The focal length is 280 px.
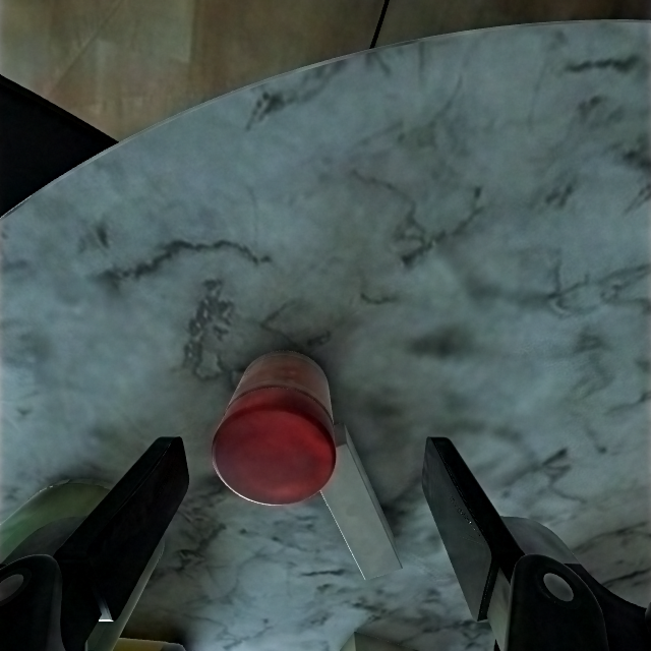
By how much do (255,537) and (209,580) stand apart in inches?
1.95

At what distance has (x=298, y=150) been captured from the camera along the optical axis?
0.390ft

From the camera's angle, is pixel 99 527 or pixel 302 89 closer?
pixel 99 527

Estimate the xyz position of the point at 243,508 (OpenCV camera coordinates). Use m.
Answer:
(-0.050, 0.111, 0.171)

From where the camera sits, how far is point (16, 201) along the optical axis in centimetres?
22.0

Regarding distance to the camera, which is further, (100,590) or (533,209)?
(533,209)

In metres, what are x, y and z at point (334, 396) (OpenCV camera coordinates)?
(0.005, 0.038, 0.152)

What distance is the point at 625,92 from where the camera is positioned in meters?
0.116

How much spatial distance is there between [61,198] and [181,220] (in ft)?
0.166

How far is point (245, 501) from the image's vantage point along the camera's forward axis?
0.557 ft

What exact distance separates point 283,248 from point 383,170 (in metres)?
0.056

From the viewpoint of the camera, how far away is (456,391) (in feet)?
0.501

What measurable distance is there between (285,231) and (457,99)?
8.9 centimetres

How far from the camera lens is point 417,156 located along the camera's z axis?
12.1 centimetres

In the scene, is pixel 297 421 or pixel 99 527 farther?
pixel 297 421

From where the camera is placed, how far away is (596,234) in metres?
0.132

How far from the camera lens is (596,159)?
123mm
